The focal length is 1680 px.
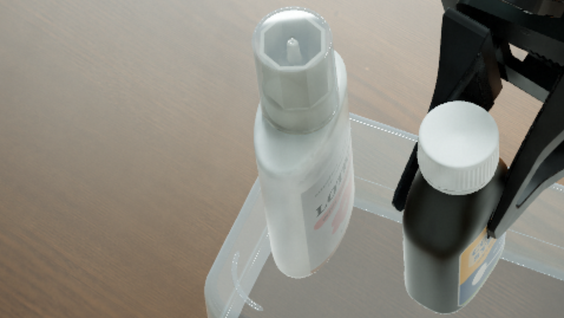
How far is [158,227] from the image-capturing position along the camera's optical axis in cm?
85.4

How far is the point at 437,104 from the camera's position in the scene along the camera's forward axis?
65.7 centimetres

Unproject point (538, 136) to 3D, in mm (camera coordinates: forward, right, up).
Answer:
(642, 98, 9)

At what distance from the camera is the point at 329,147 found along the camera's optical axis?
2.139 ft

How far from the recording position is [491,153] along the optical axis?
608 mm

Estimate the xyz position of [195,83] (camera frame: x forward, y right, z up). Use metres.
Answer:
(0.896, -0.046, 0.040)

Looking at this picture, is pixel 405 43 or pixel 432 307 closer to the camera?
pixel 432 307

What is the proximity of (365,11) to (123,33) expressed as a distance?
132 mm

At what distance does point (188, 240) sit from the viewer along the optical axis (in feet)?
2.79

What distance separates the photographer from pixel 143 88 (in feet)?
2.94

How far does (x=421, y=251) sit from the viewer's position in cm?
65.2

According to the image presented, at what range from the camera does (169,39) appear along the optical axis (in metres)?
0.91

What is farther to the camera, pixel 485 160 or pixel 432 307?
pixel 432 307

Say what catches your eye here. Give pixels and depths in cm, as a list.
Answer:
- white bottle [314,183]: 65.7 cm
- dark bottle [447,220]: 63.4 cm

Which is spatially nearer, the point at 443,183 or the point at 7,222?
the point at 443,183

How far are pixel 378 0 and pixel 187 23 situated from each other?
10.5 centimetres

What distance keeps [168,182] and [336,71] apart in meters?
0.23

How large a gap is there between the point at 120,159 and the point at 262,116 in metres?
0.24
